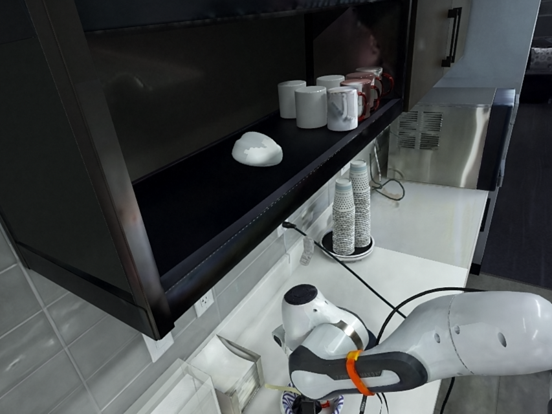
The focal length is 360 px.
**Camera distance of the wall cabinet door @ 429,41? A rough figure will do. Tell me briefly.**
126 cm.

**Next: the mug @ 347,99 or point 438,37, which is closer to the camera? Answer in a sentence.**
The mug @ 347,99 is nearer.

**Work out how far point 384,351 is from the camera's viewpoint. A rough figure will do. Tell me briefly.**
54 cm from the camera.

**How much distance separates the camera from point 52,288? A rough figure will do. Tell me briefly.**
64 cm.

